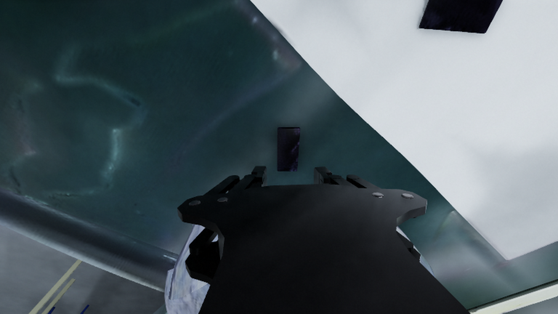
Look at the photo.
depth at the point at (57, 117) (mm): 139
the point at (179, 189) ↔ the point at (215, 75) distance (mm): 111
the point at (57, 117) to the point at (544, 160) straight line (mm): 396
